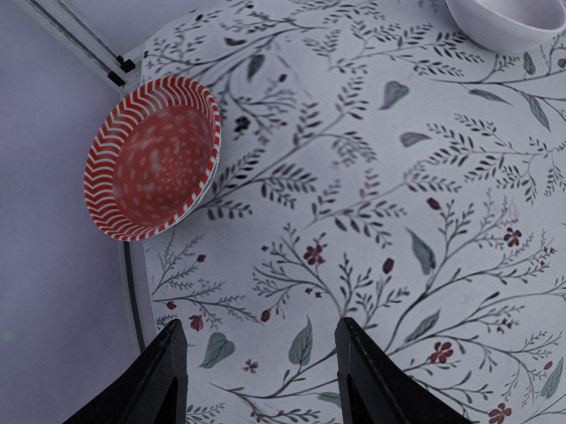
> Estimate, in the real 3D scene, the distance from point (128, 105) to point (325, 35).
7.0 inches.
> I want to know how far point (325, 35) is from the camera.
8.7 inches.
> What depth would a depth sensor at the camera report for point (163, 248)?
8.3 inches.
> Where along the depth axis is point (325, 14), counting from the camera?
8.9 inches.
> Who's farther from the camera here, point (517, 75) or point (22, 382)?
Point (517, 75).
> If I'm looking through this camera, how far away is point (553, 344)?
4.9 inches.
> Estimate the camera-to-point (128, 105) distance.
7.6 inches.
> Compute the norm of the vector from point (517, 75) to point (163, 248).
13.2 inches.
